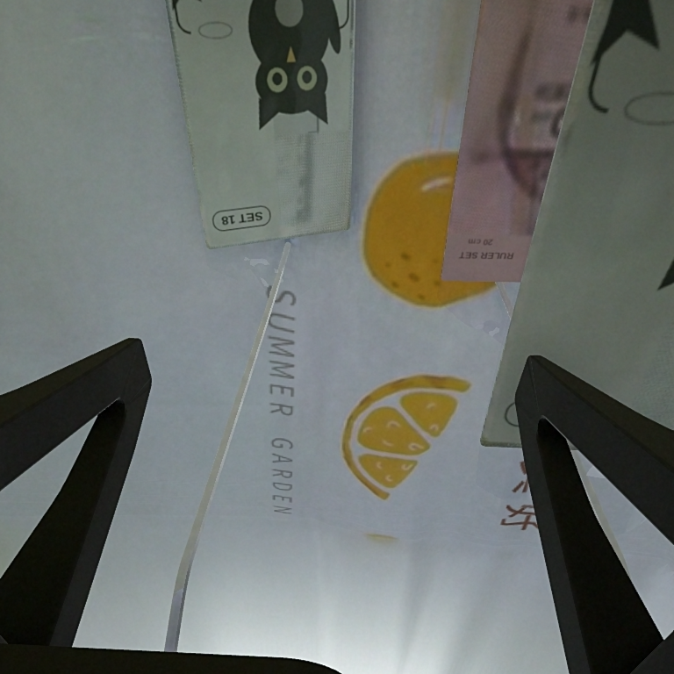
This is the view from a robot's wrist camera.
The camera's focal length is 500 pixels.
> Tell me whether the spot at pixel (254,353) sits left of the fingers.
yes
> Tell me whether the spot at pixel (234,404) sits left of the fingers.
yes
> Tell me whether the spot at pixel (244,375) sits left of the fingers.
yes
